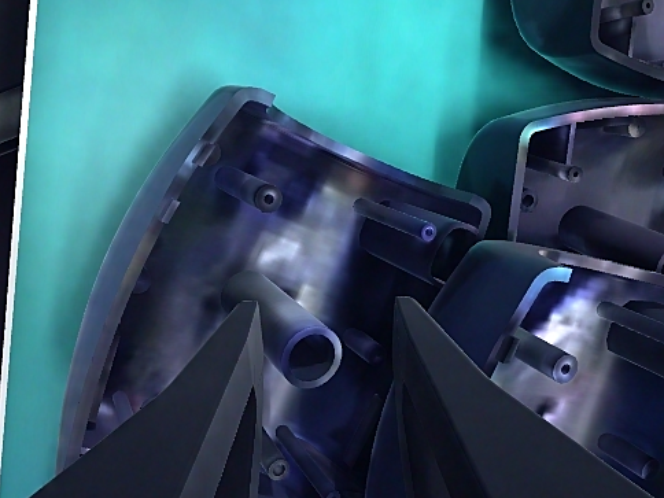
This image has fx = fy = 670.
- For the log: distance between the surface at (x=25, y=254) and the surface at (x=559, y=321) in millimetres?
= 174
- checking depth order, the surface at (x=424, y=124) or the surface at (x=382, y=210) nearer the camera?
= surface at (x=382, y=210)
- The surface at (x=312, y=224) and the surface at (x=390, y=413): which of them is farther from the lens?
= surface at (x=312, y=224)
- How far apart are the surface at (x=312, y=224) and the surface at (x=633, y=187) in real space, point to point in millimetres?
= 138
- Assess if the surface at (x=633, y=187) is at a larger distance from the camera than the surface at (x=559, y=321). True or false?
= True
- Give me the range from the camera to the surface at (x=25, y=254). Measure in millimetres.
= 217
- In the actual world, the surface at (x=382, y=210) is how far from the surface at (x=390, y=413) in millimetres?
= 69
